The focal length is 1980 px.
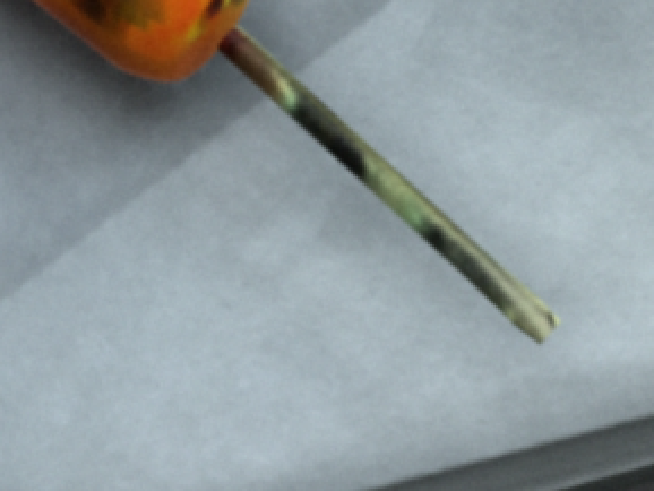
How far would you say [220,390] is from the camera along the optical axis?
0.38 metres

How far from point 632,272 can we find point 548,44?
0.165 feet

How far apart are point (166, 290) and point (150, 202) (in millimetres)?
18

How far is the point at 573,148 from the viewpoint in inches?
15.74

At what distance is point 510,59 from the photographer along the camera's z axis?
1.324ft

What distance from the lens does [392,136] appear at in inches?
15.61

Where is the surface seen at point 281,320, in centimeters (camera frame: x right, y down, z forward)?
(-0.9, 1.4, 38.3)

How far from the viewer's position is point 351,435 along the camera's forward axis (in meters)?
0.38

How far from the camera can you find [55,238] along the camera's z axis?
38.3 cm

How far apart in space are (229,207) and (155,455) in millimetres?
51

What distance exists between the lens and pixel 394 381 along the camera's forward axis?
38.2 centimetres

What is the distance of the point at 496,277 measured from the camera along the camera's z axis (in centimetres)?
35.7

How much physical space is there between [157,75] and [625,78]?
100 millimetres

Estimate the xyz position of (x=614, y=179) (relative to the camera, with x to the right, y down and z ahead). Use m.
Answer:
(0.058, -0.013, 0.399)

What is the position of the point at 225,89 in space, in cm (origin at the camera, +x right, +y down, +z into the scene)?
(-2.0, -3.1, 39.5)

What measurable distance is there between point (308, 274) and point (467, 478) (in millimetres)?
53

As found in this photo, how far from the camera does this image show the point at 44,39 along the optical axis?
15.53 inches
